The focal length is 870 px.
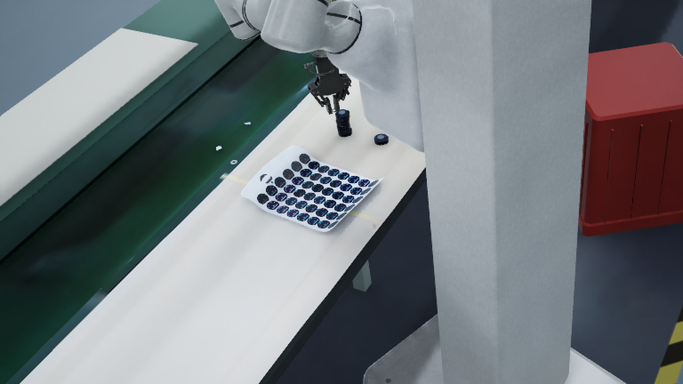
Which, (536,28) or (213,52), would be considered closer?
(536,28)

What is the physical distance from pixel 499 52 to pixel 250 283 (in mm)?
640

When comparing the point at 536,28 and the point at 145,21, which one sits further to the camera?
the point at 145,21

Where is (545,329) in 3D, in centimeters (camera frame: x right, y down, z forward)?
(39.1, 26.3, 167.2)

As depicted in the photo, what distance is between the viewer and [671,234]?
2.571m

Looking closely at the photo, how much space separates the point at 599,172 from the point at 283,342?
1.344 meters

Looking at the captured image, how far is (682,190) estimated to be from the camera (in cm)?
253.2

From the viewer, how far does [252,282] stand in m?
1.570

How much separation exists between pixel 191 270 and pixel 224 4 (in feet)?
1.612

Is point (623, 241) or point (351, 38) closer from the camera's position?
point (351, 38)

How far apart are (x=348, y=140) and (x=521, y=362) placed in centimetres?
58.1

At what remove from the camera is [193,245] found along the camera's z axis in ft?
5.468

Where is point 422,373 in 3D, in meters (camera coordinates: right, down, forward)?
(0.179, 0.401, 1.925)

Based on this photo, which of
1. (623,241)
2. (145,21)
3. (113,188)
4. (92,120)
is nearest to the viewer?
(113,188)

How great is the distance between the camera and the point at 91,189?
1.861 m

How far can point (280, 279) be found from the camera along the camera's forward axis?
1.566 m

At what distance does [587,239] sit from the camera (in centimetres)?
259.7

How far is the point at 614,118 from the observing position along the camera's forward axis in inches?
92.70

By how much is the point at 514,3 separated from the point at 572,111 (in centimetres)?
28.7

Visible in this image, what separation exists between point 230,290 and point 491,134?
22.36 inches

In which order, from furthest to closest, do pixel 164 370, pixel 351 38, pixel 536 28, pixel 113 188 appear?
pixel 113 188
pixel 164 370
pixel 351 38
pixel 536 28

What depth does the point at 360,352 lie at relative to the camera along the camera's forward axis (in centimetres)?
237.2

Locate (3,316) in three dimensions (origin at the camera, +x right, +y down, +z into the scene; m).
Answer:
(-0.618, 0.228, 1.594)
